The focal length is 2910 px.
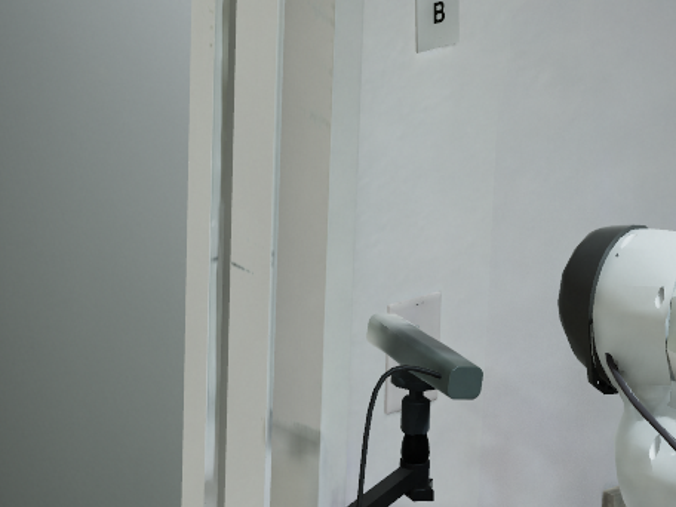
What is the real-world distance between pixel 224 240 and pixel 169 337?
4.322 feet

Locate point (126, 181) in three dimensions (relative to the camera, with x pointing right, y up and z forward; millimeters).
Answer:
(-299, 102, 4152)

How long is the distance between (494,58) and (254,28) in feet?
0.815

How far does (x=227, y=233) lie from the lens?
282.9 cm

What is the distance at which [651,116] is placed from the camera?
2999 mm

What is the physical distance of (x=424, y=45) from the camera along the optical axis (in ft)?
9.022

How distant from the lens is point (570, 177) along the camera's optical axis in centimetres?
293.8

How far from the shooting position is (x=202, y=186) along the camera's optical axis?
2.817m

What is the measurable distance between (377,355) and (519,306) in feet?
0.634

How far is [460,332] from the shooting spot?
9.466 feet

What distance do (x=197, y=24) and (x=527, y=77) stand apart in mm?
332

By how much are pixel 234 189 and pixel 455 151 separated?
21.7cm

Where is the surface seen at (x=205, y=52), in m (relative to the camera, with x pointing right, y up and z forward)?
(-0.126, 0.191, 2.778)

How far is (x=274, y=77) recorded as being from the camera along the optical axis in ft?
8.925

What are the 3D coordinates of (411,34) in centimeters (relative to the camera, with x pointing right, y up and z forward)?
(6.9, 20.6, 273.9)

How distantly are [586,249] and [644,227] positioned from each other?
53mm

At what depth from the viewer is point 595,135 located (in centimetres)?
294.8

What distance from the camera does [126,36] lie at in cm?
409.3
